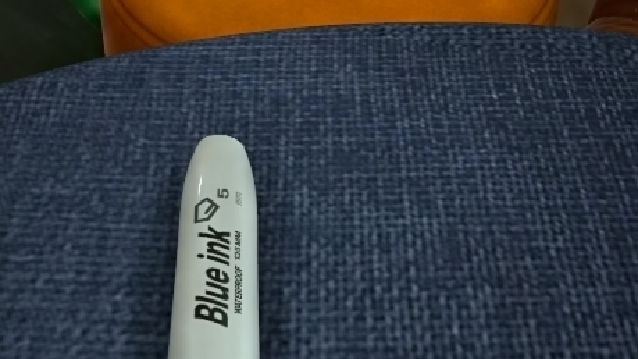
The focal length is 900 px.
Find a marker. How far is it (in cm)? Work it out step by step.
Pixel: (213, 323)
Edges: (175, 267), (256, 267)
Size in pixels = 256 - 175 = 81 px
Actual size: about 2.0 cm
Depth = focal length * actual size / size in pixels = 900 * 2.0 / 81 = 22.2 cm
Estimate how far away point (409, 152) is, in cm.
26.8
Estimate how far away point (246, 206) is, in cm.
23.4
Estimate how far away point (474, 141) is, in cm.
27.0
